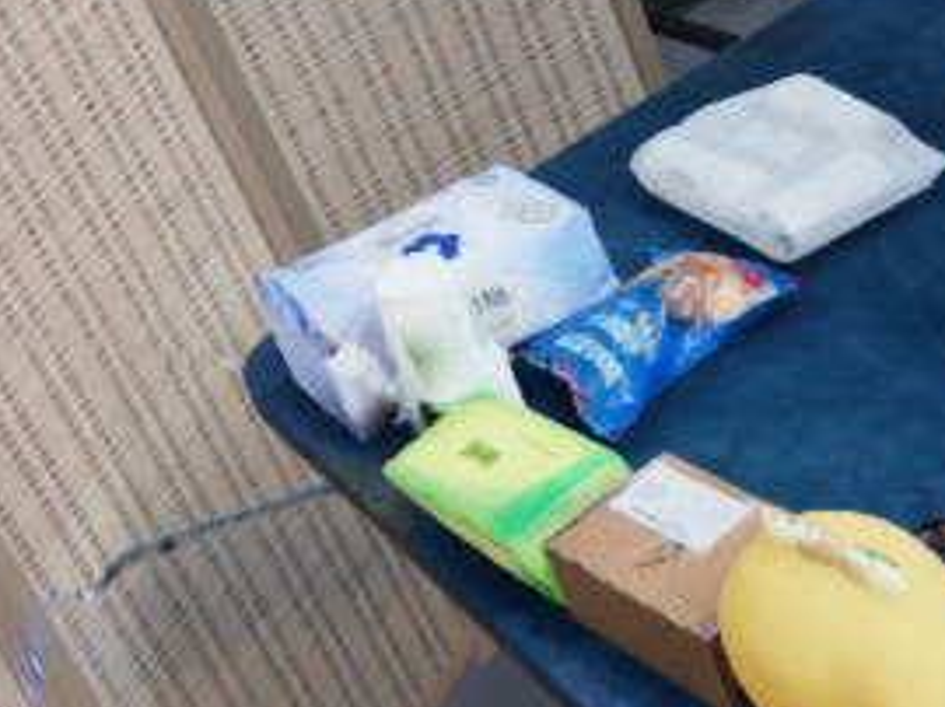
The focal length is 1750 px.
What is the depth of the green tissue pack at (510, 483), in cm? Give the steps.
Real size ~ 8.8 cm
Edges: (470, 542), (552, 423)
Size in pixels = sqrt((552 - 470)**2 + (542 - 423)**2) = 145 px
Depth = focal length * real size / size in pixels = 1750 * 8.8 / 145 = 106.2 cm
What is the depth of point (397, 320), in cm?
109.1
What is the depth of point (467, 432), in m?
1.06
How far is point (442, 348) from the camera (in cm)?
109.2
